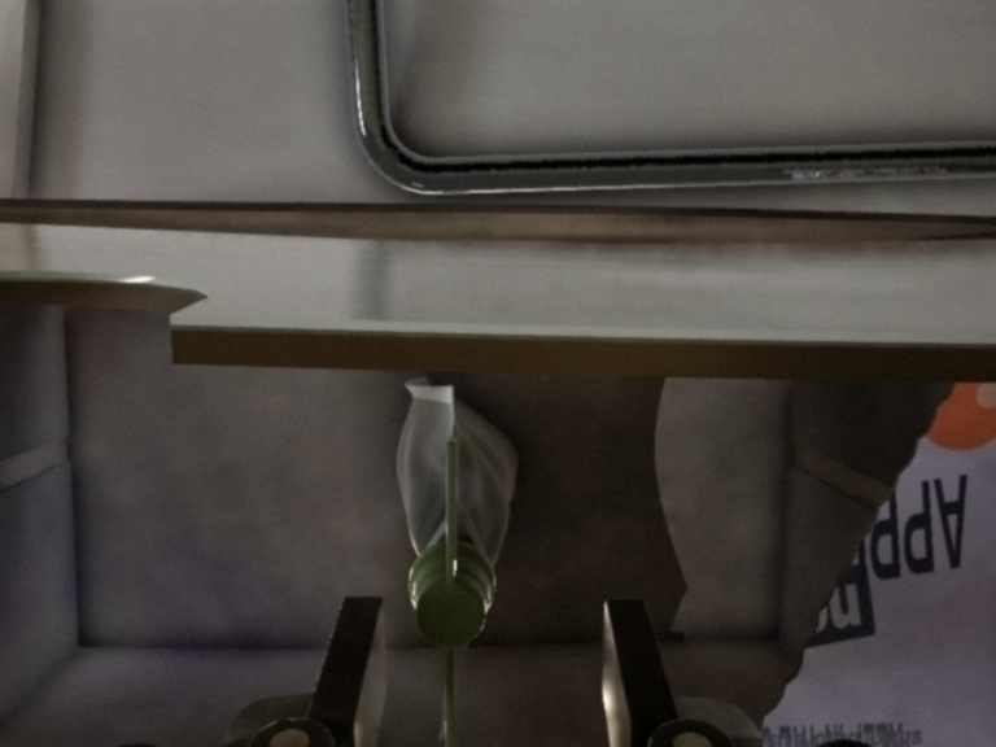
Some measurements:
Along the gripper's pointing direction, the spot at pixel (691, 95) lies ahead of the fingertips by 15.5 cm.
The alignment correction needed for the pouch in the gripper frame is 1.3 cm to the left and 2.3 cm up.
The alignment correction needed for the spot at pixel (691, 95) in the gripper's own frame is 6.3 cm to the right and 10.2 cm up.
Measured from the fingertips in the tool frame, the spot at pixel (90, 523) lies 13.4 cm to the left, 3.4 cm down and 12.4 cm forward.
